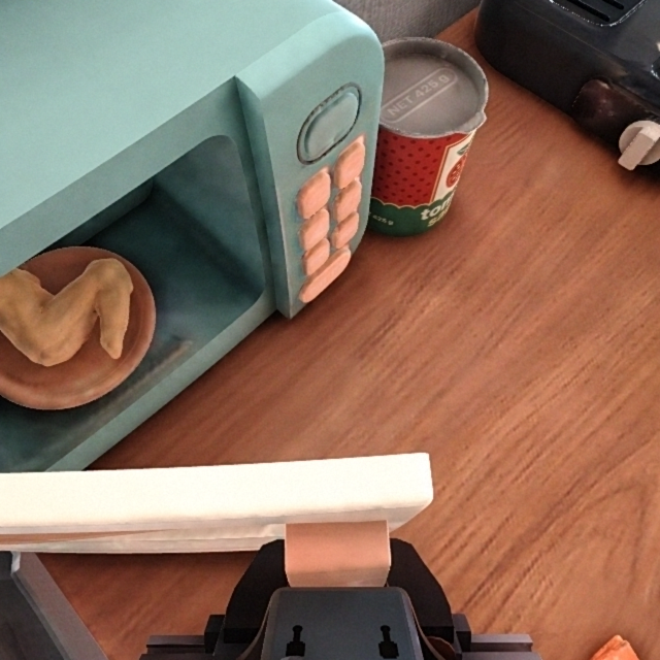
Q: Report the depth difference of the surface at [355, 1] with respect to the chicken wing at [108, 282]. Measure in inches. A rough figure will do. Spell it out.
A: Three inches
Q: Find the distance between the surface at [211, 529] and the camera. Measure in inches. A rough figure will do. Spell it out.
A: Nine inches
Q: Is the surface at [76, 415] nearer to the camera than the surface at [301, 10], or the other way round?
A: The surface at [301, 10]
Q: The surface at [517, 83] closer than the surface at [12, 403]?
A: No
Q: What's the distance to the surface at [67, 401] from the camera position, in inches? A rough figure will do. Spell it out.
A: Nine inches
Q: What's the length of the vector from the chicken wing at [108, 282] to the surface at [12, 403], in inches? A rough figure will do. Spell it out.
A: Three inches
